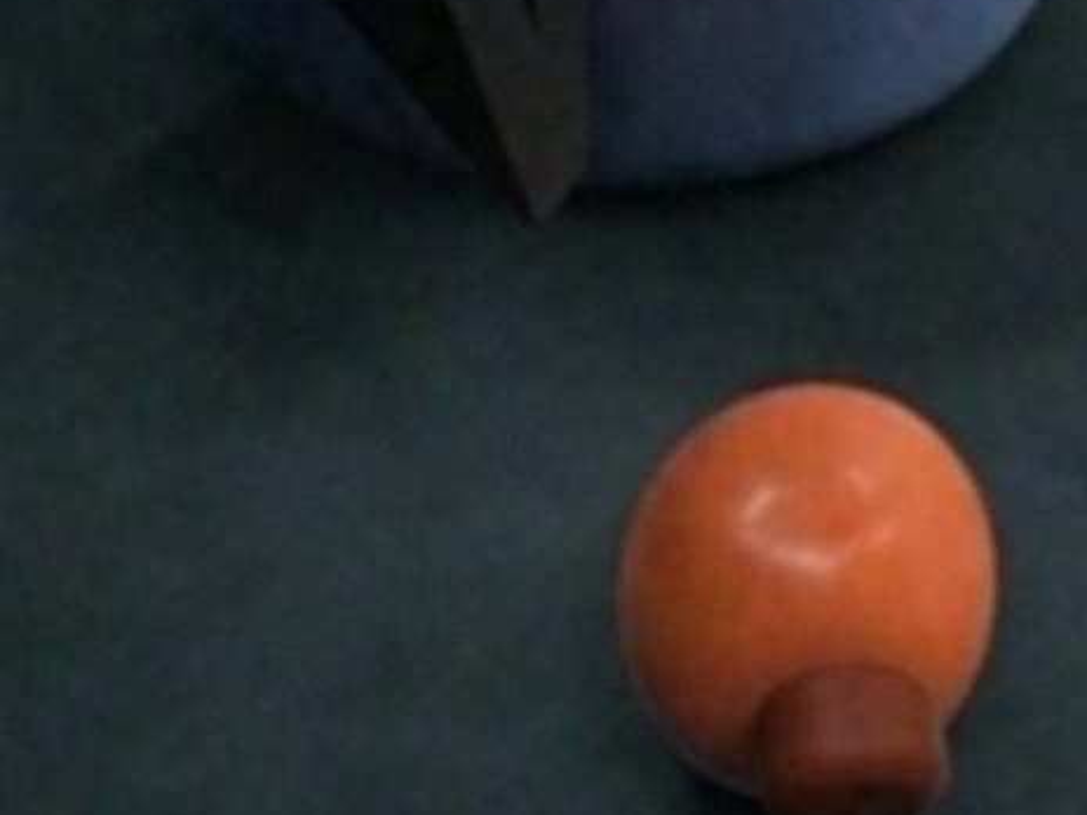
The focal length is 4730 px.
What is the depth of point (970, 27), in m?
0.479
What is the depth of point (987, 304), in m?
0.467
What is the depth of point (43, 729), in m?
0.423
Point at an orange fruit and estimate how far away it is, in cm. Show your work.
Pixel: (761, 597)
Edge pixels: (748, 791), (864, 392)
Size in the image = √((864 − 748)² + (791 − 392)²) = 416 px
True size ≈ 3.5 cm
Depth = focal length × true size / size in the image = 4730 × 3.5 / 416 = 39.8 cm
